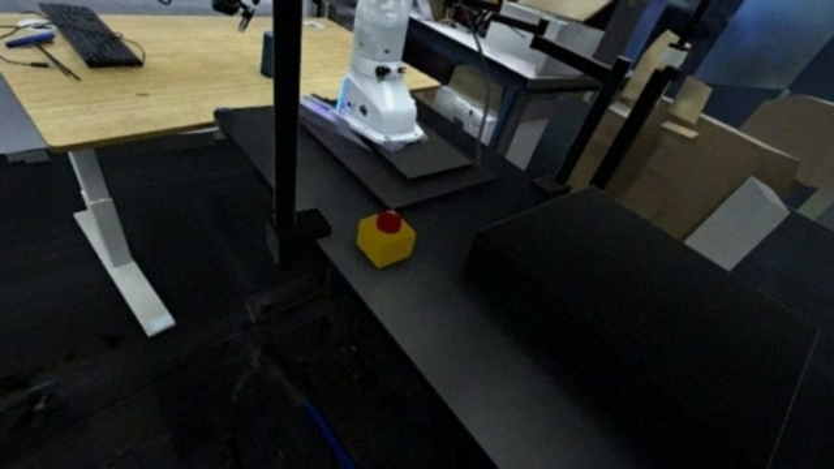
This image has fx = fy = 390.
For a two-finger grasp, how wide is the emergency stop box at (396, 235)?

8.2 centimetres

